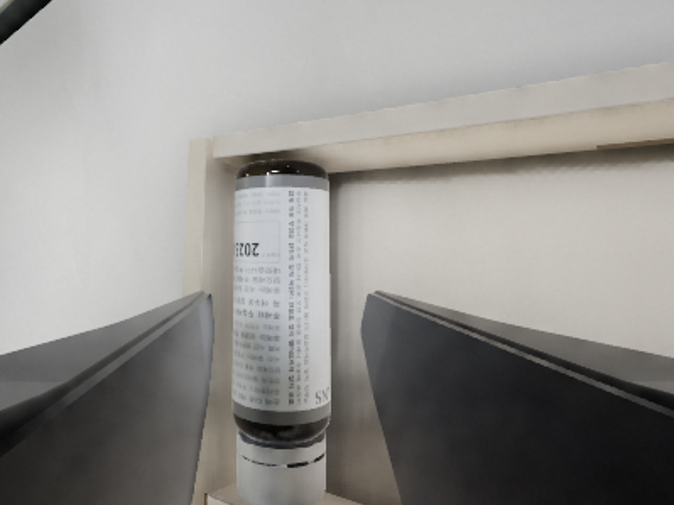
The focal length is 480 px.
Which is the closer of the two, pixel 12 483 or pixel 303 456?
pixel 12 483

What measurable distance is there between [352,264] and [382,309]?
0.04 m

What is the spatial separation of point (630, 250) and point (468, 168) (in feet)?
0.11

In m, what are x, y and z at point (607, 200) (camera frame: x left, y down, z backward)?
(-0.051, -0.011, -0.102)

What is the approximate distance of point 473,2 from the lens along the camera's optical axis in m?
0.11

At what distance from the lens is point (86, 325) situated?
17.4cm

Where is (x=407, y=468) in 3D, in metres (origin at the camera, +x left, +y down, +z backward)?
(-0.009, 0.030, -0.075)

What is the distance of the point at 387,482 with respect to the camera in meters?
0.12

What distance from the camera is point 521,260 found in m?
0.11

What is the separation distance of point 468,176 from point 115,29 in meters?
0.15

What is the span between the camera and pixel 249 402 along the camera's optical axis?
109 millimetres

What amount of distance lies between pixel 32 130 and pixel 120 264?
87mm

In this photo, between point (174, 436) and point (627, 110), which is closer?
point (174, 436)

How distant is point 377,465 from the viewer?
0.12 metres

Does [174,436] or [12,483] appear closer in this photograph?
[12,483]

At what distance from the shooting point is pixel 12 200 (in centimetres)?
20.0

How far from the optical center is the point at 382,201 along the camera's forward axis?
4.79 inches
